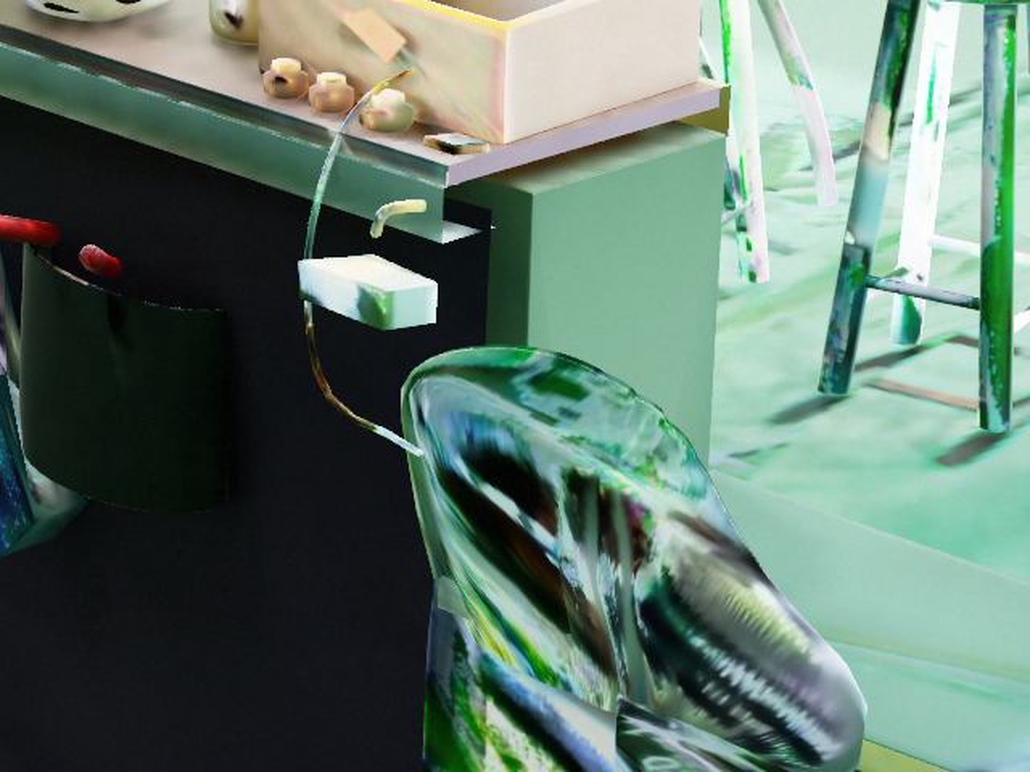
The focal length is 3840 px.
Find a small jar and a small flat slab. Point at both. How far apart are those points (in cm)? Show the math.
Small jar: pixel (293, 84), depth ≈ 271.5 cm
Small flat slab: pixel (449, 142), depth ≈ 261.2 cm
Offset in the image plane ≈ 11.9 cm
Depth offset = 271.5 − 261.2 = 10.3 cm
Straight-line distance = √(offset in the image plane² + depth offset²) = √(11.9² + 10.3²) = 15.7 cm
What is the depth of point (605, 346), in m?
2.758
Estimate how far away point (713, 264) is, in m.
2.824
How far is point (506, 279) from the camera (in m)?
2.692
